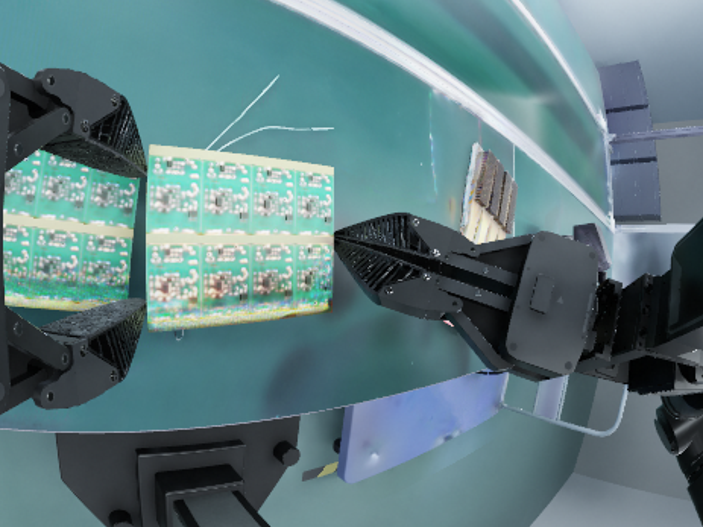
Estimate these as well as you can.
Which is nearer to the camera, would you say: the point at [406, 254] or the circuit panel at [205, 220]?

circuit panel at [205, 220]

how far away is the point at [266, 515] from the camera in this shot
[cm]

117.3

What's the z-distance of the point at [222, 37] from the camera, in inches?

10.3

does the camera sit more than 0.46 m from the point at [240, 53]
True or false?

False.

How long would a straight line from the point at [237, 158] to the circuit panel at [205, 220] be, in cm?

4.1

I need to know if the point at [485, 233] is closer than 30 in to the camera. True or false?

True.

